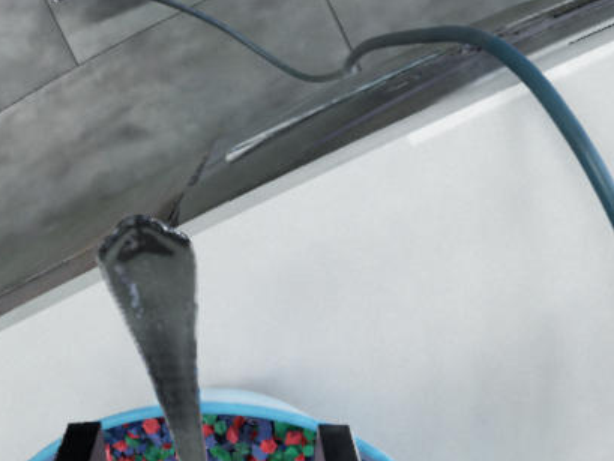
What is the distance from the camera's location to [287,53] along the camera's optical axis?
1.05m

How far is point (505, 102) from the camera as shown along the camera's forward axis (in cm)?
23.1

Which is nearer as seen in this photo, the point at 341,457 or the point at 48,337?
the point at 341,457

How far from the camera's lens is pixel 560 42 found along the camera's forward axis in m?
0.28

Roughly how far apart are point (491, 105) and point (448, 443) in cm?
15.1

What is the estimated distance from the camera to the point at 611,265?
25.3 centimetres

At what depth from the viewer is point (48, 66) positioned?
999 mm

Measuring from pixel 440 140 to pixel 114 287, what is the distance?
14.3 cm

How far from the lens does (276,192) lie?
23.4cm

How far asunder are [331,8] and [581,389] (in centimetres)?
91.8

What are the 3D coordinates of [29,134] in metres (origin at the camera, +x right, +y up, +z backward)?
(-0.513, 0.185, -1.020)

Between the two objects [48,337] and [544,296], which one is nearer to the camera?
[48,337]

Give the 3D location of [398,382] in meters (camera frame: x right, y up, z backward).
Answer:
(0.040, -0.065, -0.251)

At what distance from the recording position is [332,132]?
10.60 inches

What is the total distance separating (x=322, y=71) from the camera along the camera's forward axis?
1.07 metres

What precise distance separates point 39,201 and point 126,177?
178mm

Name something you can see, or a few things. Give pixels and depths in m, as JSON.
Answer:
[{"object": "metal spoon", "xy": [156, 289], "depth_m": 0.145}, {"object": "cable", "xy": [598, 180], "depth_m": 0.199}]
